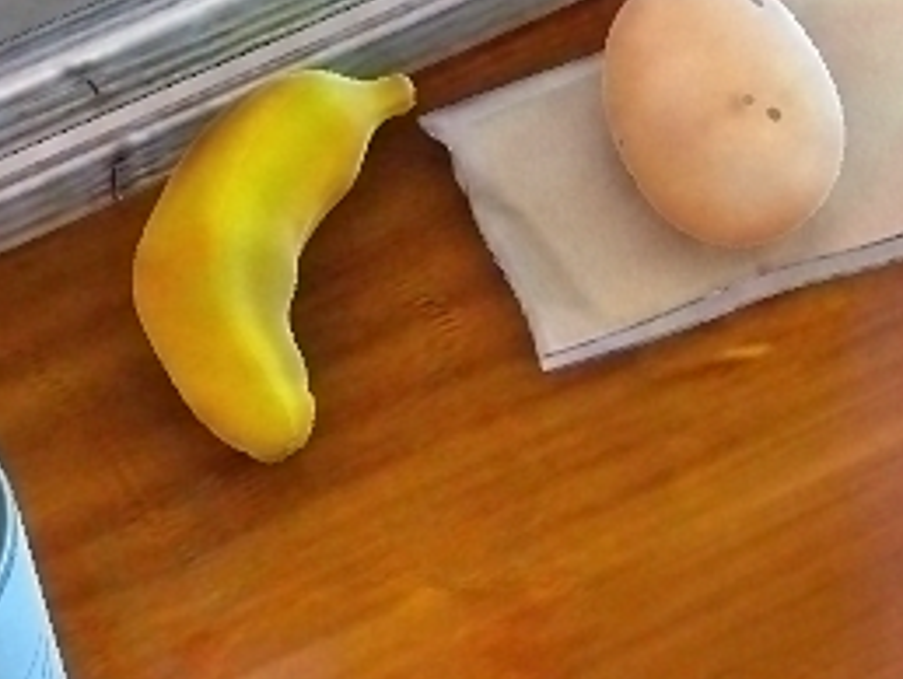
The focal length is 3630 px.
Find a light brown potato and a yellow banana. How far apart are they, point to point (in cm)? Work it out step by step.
Light brown potato: pixel (694, 113), depth ≈ 63.6 cm
Yellow banana: pixel (208, 344), depth ≈ 63.0 cm
Difference in the image plane ≈ 9.4 cm
Depth difference = 63.6 − 63.0 = 0.6 cm
Total distance = √(difference in the image plane² + depth difference²) = √(9.4² + 0.6²) = 9.4 cm
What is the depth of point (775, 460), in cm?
62.3
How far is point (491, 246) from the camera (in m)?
0.661
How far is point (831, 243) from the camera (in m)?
0.651
